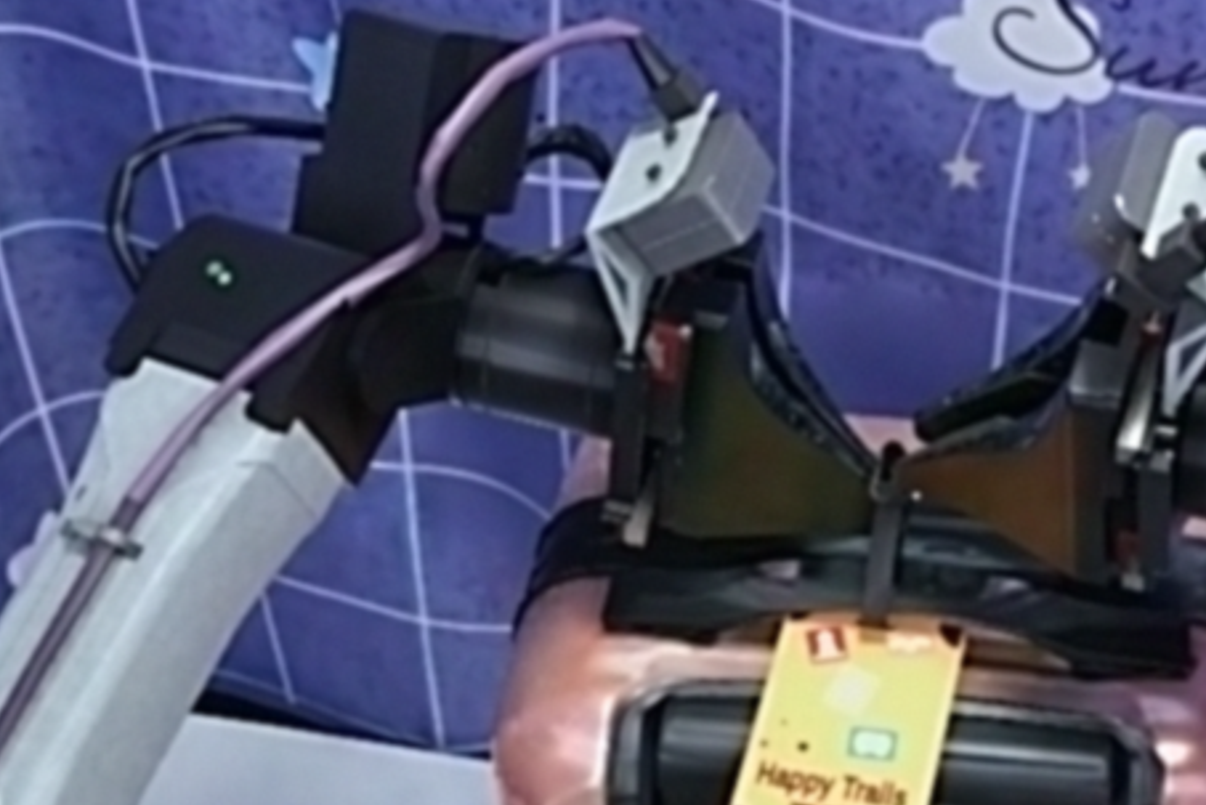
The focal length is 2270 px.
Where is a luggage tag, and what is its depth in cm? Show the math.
Position in the image: (875, 708)
Edge pixels: (778, 640), (955, 685)
Size in pixels = sqrt((955 - 778)**2 + (685 - 640)**2) = 183 px
Actual size ~ 6.6 cm
Depth = focal length * actual size / size in pixels = 2270 * 6.6 / 183 = 81.9 cm
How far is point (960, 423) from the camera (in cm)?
77.9
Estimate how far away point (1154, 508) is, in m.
0.708
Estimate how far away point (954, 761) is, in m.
0.795
